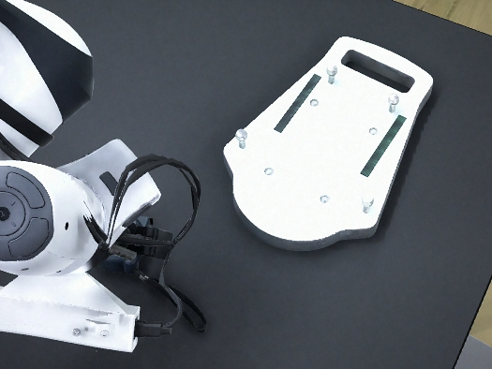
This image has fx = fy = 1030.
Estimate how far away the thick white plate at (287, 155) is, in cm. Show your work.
Actual size: about 17.0 cm
Edges: (256, 118), (396, 174)
Size in the image = sqrt((396 - 256)^2 + (174 - 118)^2) = 151 px
Distance from the camera = focal length * actual size / size in the image = 1030 * 17.0 / 151 = 116.0 cm
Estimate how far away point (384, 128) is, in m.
1.150
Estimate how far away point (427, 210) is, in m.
1.123
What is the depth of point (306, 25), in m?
1.254
